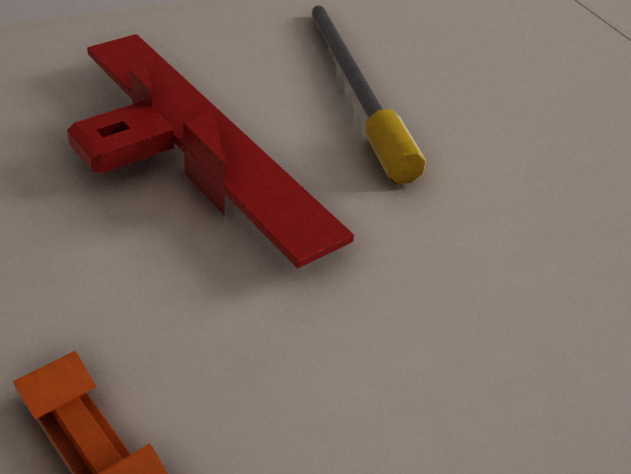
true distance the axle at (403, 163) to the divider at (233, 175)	7.2 centimeters
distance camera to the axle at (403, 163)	32.7 centimeters
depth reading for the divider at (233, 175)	30.7 centimeters
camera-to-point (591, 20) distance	46.5 centimeters
